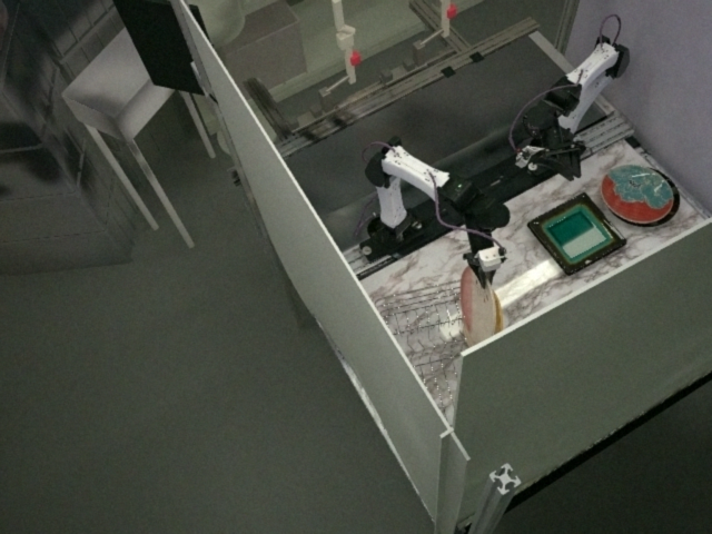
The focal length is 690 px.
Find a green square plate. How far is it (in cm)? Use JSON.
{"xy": [576, 223], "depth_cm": 211.4}
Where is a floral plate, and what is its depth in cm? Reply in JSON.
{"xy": [638, 189], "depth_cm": 214.5}
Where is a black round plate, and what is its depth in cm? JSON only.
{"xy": [660, 221], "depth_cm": 208.0}
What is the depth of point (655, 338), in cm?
111.0
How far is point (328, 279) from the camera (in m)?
1.37
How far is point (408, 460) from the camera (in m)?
1.61
